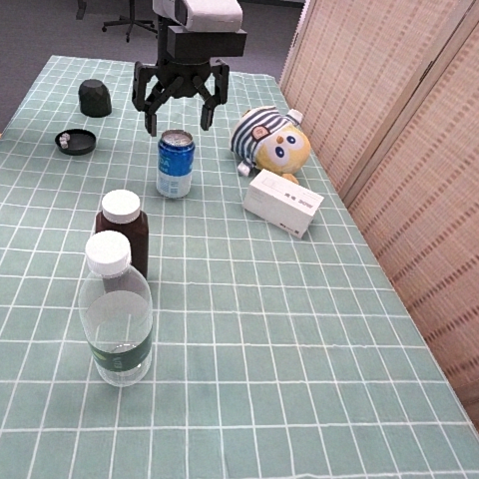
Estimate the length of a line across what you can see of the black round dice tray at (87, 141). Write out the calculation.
Real size ~ 8.5 cm
Edges: (55, 142), (96, 142)
Apparent size = 96 - 55 = 41 px
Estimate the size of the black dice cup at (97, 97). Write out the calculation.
Real size ~ 7.4 cm
Edges: (78, 100), (110, 96)
Apparent size = sqrt((110 - 78)**2 + (100 - 96)**2) = 32 px
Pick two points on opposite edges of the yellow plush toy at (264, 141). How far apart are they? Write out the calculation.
Real size ~ 16.2 cm
Edges: (230, 136), (310, 149)
Apparent size = sqrt((310 - 230)**2 + (149 - 136)**2) = 81 px
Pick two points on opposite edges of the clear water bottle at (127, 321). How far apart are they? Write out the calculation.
Real size ~ 5.9 cm
Edges: (83, 330), (152, 316)
Apparent size = sqrt((152 - 83)**2 + (330 - 316)**2) = 70 px
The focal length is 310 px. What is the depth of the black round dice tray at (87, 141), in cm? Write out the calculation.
Distance = focal length * real size / apparent size = 310 * 8.5 / 41 = 64.3 cm
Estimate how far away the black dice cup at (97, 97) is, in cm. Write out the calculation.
Distance = focal length * real size / apparent size = 310 * 7.4 / 32 = 71.7 cm
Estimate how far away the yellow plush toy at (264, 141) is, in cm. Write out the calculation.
Distance = focal length * real size / apparent size = 310 * 16.2 / 81 = 62.0 cm
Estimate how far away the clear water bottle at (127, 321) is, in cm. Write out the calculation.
Distance = focal length * real size / apparent size = 310 * 5.9 / 70 = 26.1 cm
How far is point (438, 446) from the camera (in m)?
0.358
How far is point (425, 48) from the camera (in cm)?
58.2
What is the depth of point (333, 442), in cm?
34.9
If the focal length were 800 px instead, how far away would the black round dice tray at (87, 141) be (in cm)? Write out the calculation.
Distance = focal length * real size / apparent size = 800 * 8.5 / 41 = 165.9 cm
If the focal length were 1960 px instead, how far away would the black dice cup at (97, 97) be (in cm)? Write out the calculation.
Distance = focal length * real size / apparent size = 1960 * 7.4 / 32 = 453.2 cm
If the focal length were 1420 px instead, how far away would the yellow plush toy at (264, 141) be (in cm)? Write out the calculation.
Distance = focal length * real size / apparent size = 1420 * 16.2 / 81 = 284.0 cm
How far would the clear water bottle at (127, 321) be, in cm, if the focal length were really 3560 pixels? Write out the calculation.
Distance = focal length * real size / apparent size = 3560 * 5.9 / 70 = 300.1 cm
